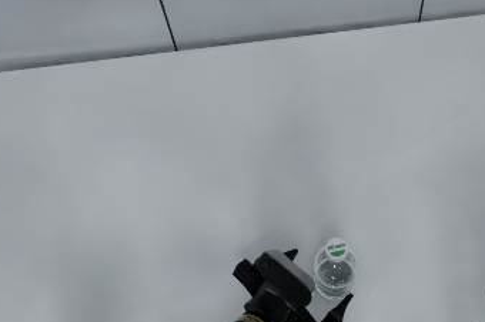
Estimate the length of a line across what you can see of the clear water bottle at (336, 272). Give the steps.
Real span ≈ 5.7 cm
Endpoints: (315, 271), (356, 273)
Apparent span = sqrt((356 - 315)^2 + (273 - 271)^2) = 41 px
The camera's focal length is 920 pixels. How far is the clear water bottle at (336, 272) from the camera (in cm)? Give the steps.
Distance from the camera = focal length * real span / apparent span = 920 * 5.7 / 41 = 127.9 cm
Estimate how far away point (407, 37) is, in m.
1.498
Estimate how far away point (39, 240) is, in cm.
137.9
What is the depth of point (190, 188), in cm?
141.0
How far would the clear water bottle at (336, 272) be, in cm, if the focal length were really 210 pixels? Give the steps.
Distance from the camera = focal length * real span / apparent span = 210 * 5.7 / 41 = 29.2 cm
